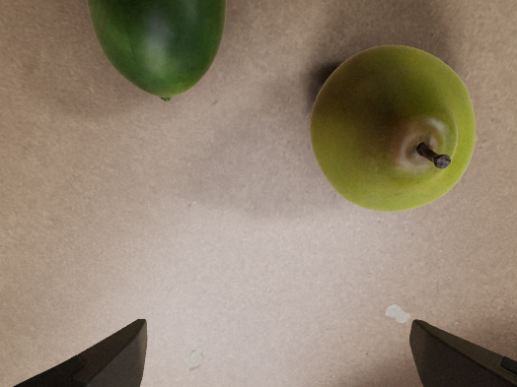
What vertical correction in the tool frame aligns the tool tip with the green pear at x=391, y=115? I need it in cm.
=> 4.9 cm up
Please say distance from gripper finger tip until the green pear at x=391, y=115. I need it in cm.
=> 9.4 cm
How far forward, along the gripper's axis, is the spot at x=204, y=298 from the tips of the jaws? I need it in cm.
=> 14.7 cm
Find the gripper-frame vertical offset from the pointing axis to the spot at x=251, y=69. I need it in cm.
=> 5.3 cm up
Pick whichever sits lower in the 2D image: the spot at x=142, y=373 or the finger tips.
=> the spot at x=142, y=373
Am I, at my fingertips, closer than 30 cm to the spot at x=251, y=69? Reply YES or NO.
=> YES
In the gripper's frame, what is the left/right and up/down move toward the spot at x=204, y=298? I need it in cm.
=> 3.1 cm left, 8.7 cm down
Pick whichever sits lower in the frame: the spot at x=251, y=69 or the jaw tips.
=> the jaw tips
